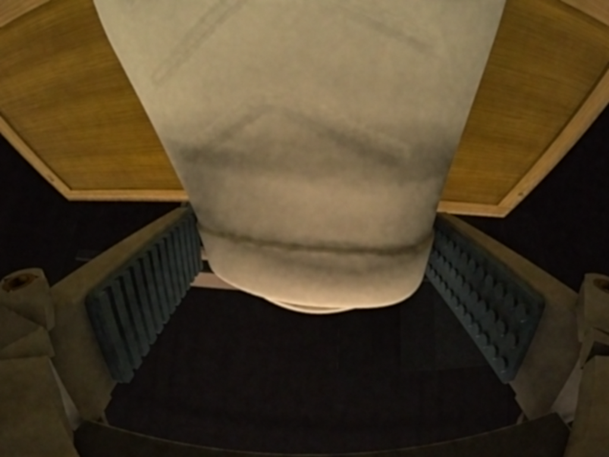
Determine whether the surface at (x=502, y=88) is located at a distance greater than 20 centimeters from the camera. (yes/no) Answer: no
Please tell me the depth of the surface at (x=140, y=252) as seen from the camera. Roughly is fine. Answer: roughly 6 centimeters
Am I right that the surface at (x=336, y=283) is closer to the camera than the surface at (x=79, y=212), or not? (yes/no) Answer: yes
From the camera, how far is the surface at (x=147, y=252)? Roughly is fine. Answer: roughly 6 centimeters
Find the real distance, not the image one, between the surface at (x=19, y=16) and the surface at (x=336, y=283). Roughly is fine. Answer: roughly 21 centimeters
